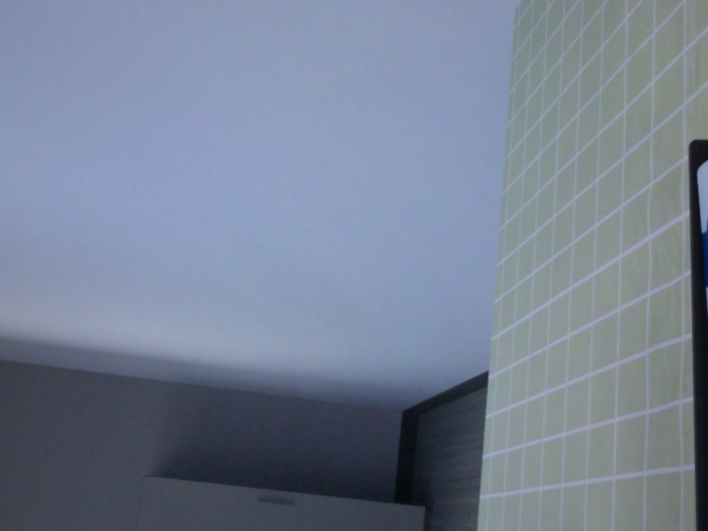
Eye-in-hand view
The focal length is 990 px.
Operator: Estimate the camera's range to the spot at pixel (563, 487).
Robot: 0.75 m
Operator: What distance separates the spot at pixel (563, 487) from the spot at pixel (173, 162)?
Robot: 1.13 m
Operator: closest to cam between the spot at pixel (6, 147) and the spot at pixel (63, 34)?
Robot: the spot at pixel (63, 34)
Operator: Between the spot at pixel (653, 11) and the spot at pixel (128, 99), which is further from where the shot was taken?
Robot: the spot at pixel (128, 99)
